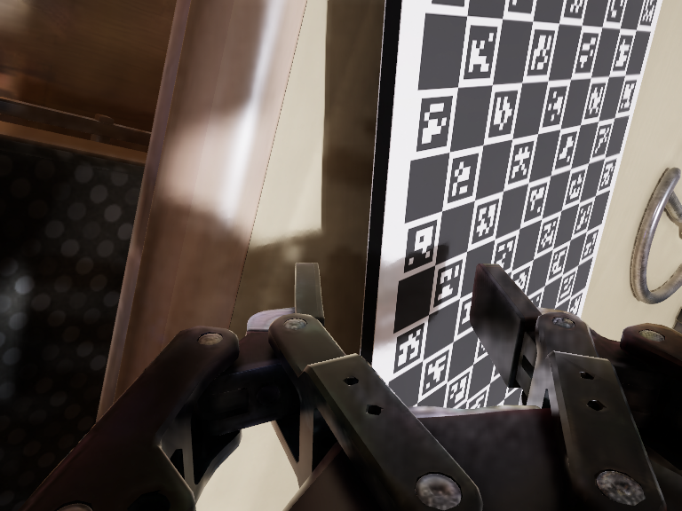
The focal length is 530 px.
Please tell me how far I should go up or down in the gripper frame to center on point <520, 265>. down: 2.0 cm
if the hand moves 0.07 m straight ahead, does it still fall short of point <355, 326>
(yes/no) no
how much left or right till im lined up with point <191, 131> left: 6.1 cm
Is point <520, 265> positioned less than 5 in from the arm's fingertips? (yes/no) yes
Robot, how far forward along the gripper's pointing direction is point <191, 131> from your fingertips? around 1.2 cm
